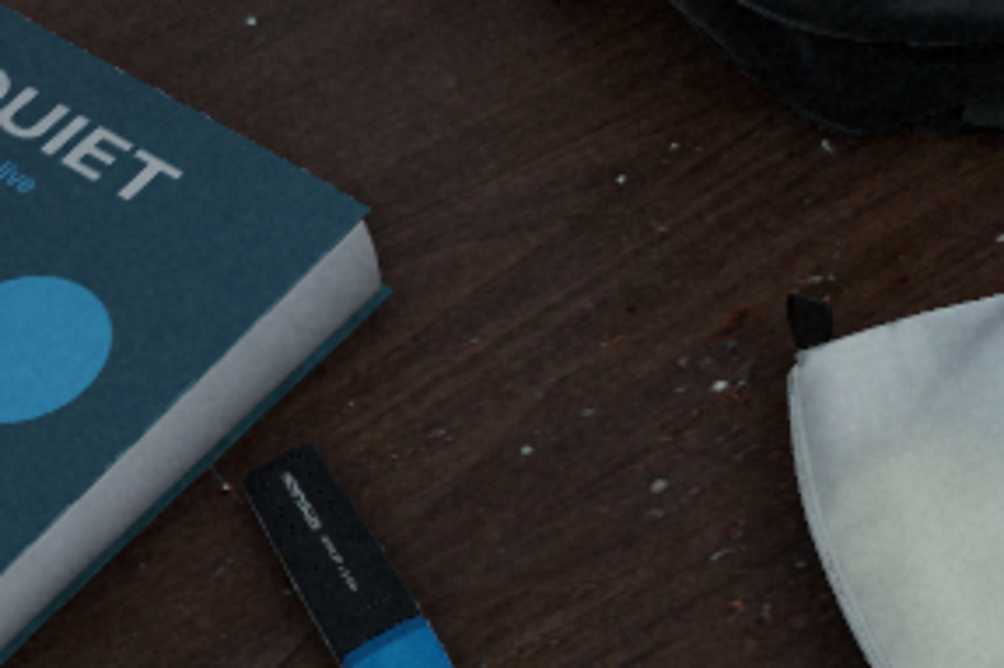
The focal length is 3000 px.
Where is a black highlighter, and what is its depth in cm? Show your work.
Location: (351, 554)
Edges: (288, 573), (366, 527)
Size in the image = √((366 − 288)² + (573 − 527)²) = 91 px
Real size ≈ 2.6 cm
Depth = focal length × real size / size in the image = 3000 × 2.6 / 91 = 85.7 cm
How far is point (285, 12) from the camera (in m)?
1.033
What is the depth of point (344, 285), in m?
0.914
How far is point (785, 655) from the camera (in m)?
0.833
